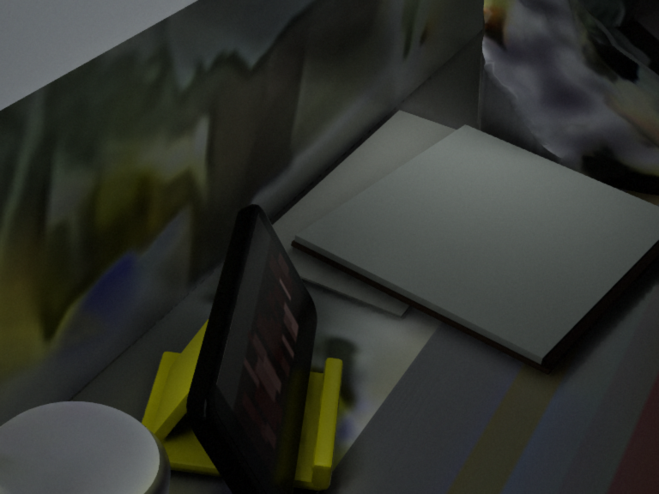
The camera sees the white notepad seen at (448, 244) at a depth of 65.4cm.
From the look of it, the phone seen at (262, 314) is 51.8cm from the camera.
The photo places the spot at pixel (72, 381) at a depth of 52.7cm.
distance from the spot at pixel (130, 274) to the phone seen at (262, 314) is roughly 6.3cm
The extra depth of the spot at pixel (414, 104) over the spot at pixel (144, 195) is 28.2cm.
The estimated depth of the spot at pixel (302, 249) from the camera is 64.2cm.
